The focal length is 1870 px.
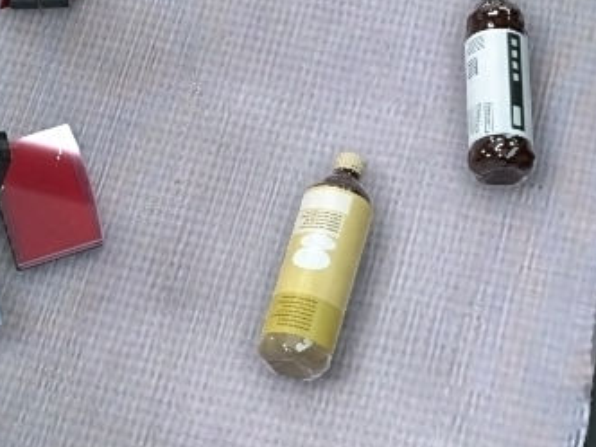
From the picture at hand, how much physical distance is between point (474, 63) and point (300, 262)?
0.836ft

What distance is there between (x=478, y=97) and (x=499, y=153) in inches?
2.48

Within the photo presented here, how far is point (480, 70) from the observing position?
1.66 metres

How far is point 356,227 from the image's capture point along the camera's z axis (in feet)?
5.23

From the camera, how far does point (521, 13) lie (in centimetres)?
169.6

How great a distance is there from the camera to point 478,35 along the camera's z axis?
167.9 cm

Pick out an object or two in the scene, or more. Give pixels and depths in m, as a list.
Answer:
- dark brown bottle [507, 103]: 1.640 m

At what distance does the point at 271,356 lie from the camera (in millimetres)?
1549

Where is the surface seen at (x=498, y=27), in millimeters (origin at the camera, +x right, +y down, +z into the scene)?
(179, -175, 1675)

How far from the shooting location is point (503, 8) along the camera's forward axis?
1684mm

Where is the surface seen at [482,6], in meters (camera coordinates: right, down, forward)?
(0.167, -0.197, 1.693)

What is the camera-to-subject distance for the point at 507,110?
64.44 inches

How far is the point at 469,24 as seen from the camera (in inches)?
66.69
